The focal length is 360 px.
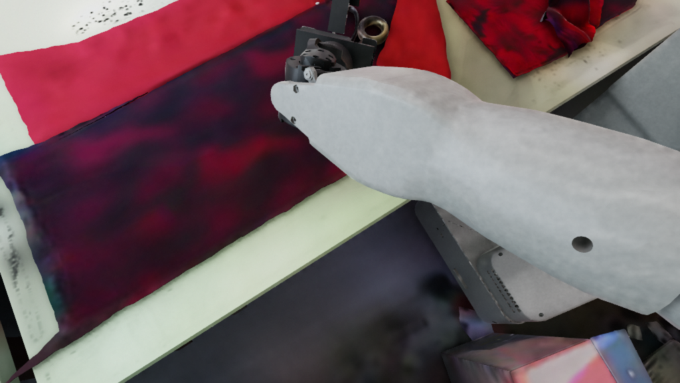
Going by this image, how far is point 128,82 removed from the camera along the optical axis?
0.561m

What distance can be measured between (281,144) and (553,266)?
392 millimetres

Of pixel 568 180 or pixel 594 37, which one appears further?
pixel 594 37

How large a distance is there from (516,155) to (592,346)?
81.3cm

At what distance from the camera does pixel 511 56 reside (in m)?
0.601

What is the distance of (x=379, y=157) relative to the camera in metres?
0.290

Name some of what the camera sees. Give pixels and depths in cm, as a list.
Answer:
- long red fabric band [63,102]: 54.6 cm

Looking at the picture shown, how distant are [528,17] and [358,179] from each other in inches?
21.20

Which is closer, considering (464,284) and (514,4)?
(514,4)

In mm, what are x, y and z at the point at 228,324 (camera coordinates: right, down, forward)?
(-393, 467, 1257)

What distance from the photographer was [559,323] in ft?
4.255

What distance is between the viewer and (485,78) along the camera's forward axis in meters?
0.592

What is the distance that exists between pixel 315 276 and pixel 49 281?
0.934 metres

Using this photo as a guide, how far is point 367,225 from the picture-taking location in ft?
1.654

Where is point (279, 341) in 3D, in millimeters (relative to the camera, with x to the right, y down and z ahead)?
(-209, 520, 1245)

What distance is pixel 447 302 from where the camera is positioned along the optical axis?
130.8 cm

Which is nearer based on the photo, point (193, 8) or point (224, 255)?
point (224, 255)

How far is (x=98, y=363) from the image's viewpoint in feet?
1.410
